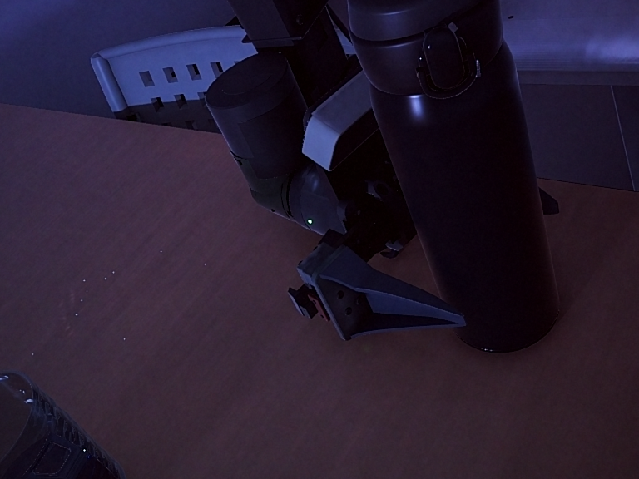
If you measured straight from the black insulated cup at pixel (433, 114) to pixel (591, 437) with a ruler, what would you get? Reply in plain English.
roughly 0.184 meters
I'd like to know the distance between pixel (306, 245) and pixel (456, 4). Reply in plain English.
Just about 0.287 meters.
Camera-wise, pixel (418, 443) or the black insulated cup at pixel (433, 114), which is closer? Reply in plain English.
Looks like the black insulated cup at pixel (433, 114).
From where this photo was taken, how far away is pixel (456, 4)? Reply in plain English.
0.256 meters, roughly.
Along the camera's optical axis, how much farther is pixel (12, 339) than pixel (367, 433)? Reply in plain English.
By about 0.185 meters.
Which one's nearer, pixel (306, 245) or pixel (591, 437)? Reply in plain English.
Pixel (591, 437) is closer to the camera.
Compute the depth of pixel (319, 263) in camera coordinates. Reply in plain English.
I'd estimate 0.387 meters.
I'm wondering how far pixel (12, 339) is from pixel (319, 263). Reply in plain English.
I'd say 0.324 meters.
